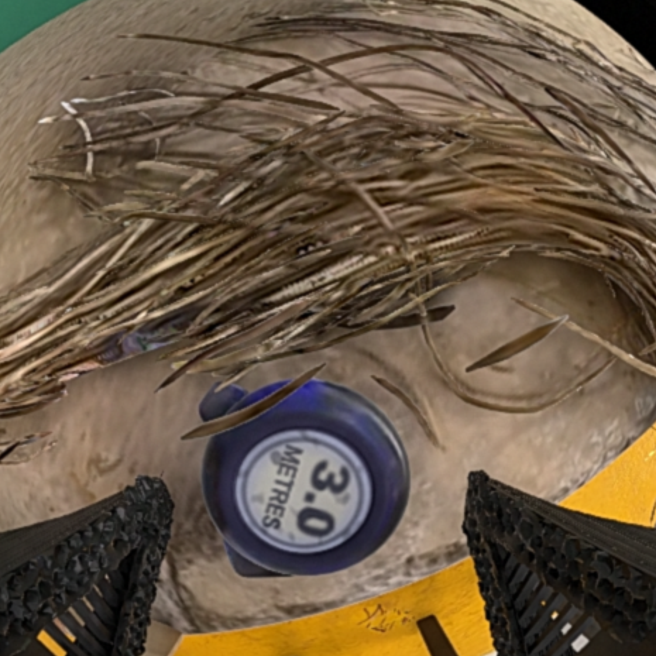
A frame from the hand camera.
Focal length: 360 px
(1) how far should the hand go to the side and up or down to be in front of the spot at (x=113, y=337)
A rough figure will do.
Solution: left by 7 cm and up by 4 cm
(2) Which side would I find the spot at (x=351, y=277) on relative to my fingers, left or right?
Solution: right
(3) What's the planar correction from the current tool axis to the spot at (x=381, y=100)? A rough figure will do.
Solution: right by 2 cm and up by 11 cm
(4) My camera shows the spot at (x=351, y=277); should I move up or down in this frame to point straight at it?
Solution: up
